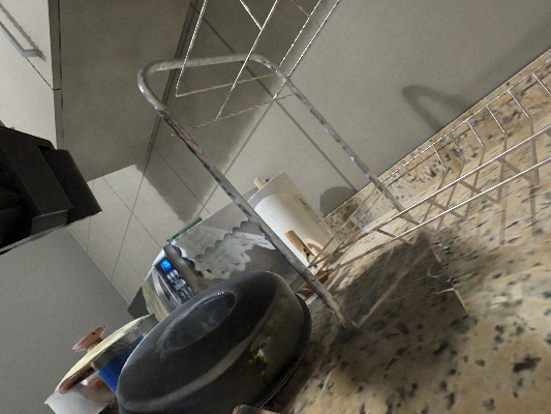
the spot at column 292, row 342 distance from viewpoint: 344 mm
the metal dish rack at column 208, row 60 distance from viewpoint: 434 mm
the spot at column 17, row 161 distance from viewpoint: 263 mm
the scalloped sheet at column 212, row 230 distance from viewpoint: 688 mm
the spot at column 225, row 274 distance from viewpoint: 654 mm
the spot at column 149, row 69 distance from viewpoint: 361 mm
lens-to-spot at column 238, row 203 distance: 342 mm
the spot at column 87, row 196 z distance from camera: 368 mm
